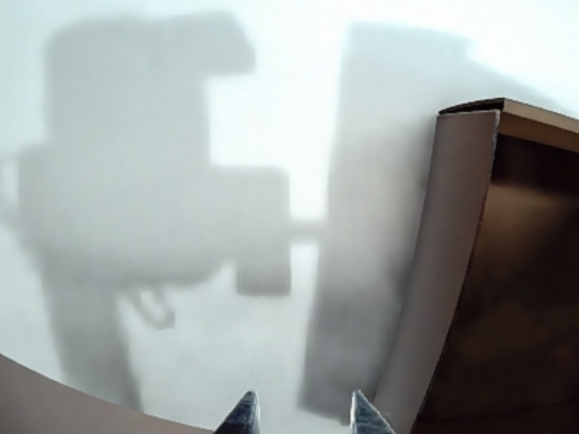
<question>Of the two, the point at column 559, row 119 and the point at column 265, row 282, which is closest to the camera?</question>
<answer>point at column 559, row 119</answer>
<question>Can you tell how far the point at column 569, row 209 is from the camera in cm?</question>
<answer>16.0</answer>
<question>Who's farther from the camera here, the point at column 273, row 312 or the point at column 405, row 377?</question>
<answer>point at column 273, row 312</answer>
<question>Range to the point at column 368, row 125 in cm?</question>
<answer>15.8</answer>
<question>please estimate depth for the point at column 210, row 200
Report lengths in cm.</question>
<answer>17.1</answer>
